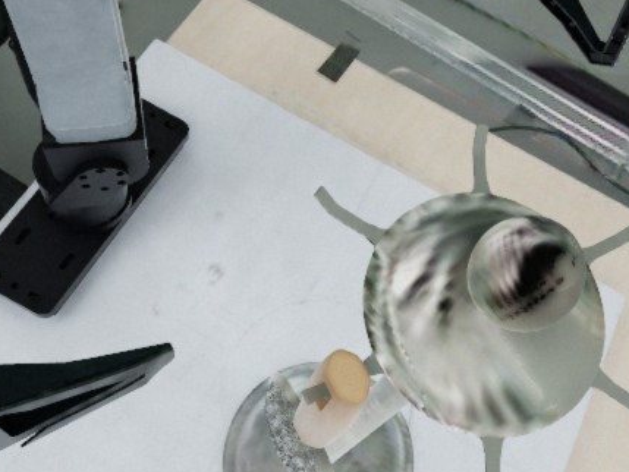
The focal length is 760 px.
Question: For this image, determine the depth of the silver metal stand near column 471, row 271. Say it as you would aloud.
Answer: Two hundred eighteen millimetres.

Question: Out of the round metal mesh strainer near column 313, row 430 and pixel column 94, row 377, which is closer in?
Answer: Pixel column 94, row 377.

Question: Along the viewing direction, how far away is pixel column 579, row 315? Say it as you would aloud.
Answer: Two hundred forty-seven millimetres.

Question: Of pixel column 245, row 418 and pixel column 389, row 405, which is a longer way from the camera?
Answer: Pixel column 245, row 418.

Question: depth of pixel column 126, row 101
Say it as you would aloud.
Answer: Four hundred eighty-one millimetres.

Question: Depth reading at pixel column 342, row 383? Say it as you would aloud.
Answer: Two hundred twenty-six millimetres.

